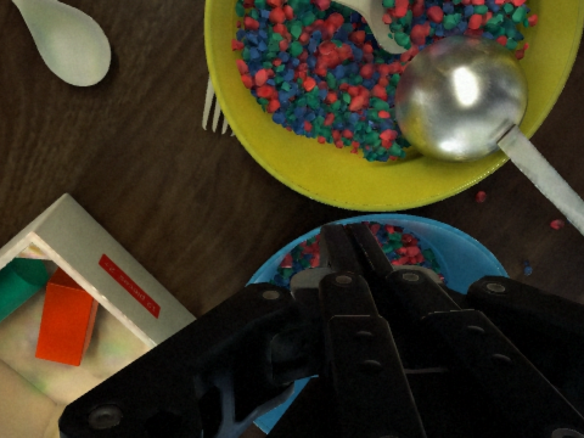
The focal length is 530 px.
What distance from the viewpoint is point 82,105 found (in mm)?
308

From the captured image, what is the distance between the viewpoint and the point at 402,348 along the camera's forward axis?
0.13 meters

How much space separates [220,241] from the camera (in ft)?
1.15

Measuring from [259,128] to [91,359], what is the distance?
220 millimetres

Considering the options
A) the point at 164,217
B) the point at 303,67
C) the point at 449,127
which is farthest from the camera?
the point at 164,217

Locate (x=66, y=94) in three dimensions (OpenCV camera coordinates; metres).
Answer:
(-0.134, -0.074, 0.304)

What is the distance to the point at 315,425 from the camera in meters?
0.09

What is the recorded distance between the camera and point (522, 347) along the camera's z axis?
0.13 meters

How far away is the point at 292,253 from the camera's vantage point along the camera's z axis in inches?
13.76

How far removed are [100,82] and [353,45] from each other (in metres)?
0.15

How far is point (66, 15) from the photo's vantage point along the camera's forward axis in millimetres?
284

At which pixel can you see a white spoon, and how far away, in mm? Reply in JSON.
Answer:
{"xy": [89, 62], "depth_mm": 293}

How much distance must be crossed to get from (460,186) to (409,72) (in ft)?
0.21

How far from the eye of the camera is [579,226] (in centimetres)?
31.8

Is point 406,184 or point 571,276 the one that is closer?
point 406,184

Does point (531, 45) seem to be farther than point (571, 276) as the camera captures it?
No

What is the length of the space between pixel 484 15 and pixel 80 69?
0.22 m

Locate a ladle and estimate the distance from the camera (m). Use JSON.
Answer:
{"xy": [473, 91], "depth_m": 0.249}

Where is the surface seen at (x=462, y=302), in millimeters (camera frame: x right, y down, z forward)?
(41, 20, 129)
